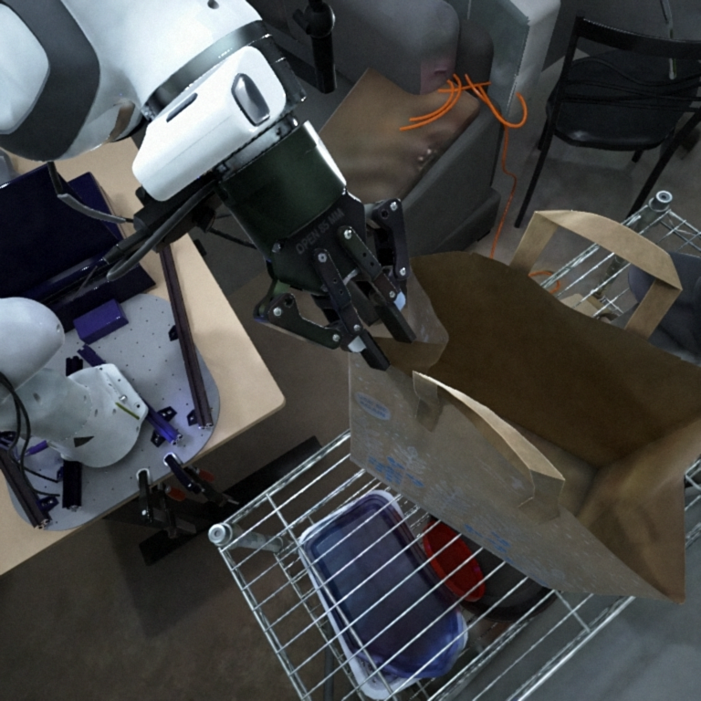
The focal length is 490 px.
From the viewpoint of this photo, pixel column 122, row 375 is 1.05 metres away.
Pixel column 626, row 85 lies at roughly 1.68 metres from the camera.
Compared with pixel column 660, row 572, pixel column 234, row 262 is farther from the lens by 1.76 metres.
